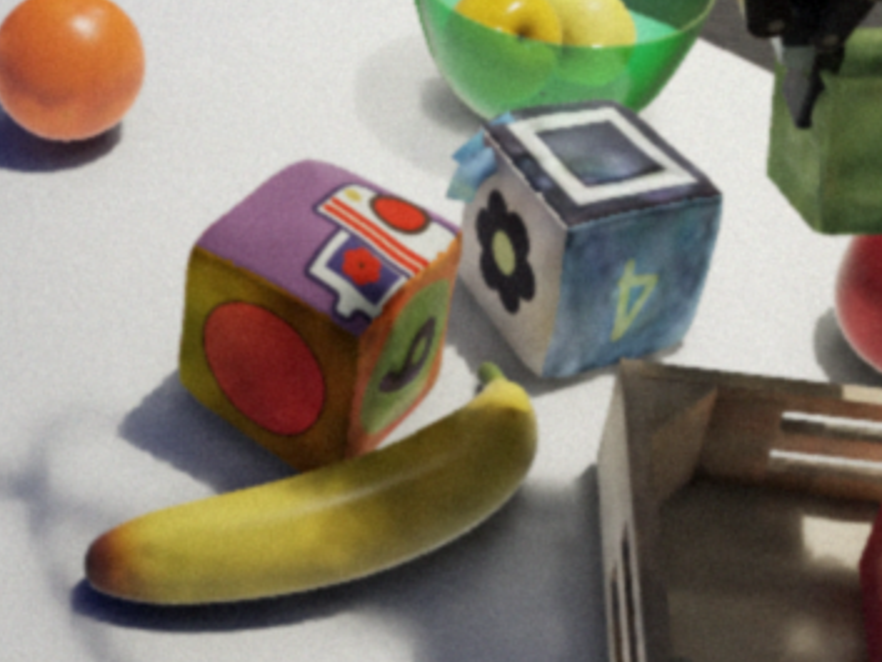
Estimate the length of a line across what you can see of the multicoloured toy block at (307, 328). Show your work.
Real span ≈ 10.5 cm
Opposite edges: (252, 438), (379, 185)
Span in the image = √((379 - 252)² + (438 - 185)²) = 283 px
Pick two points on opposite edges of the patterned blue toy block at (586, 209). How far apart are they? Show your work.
Real span ≈ 11.0 cm
Opposite edges: (568, 102), (612, 364)
Span in the image = √((612 - 568)² + (364 - 102)²) = 266 px
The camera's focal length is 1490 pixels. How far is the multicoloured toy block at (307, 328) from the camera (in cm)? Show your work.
Distance = focal length · real span / span in the image = 1490 · 10.5 / 283 = 55.3 cm
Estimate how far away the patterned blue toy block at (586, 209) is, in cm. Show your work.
Distance = focal length · real span / span in the image = 1490 · 11.0 / 266 = 61.6 cm
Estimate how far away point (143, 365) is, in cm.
59.1
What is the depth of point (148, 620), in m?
0.492
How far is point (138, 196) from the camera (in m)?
0.682
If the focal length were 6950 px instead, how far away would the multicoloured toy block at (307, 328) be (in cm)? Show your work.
Distance = focal length · real span / span in the image = 6950 · 10.5 / 283 = 257.9 cm
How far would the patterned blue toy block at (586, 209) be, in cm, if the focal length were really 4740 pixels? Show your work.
Distance = focal length · real span / span in the image = 4740 · 11.0 / 266 = 196.0 cm
